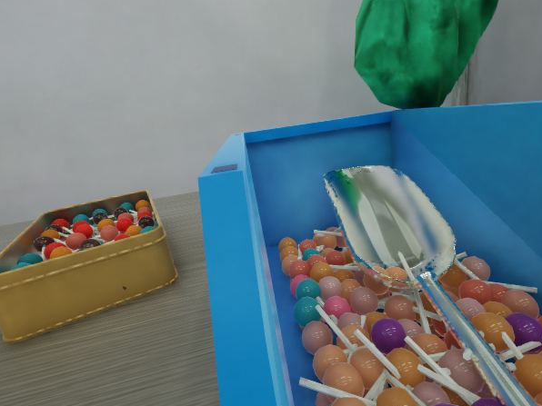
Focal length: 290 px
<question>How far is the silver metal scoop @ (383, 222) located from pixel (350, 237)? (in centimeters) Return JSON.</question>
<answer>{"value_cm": 3.1}</answer>
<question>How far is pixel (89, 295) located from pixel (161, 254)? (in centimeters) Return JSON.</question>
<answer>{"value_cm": 5.4}</answer>
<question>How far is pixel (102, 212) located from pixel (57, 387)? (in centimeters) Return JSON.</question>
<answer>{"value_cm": 24.3}</answer>
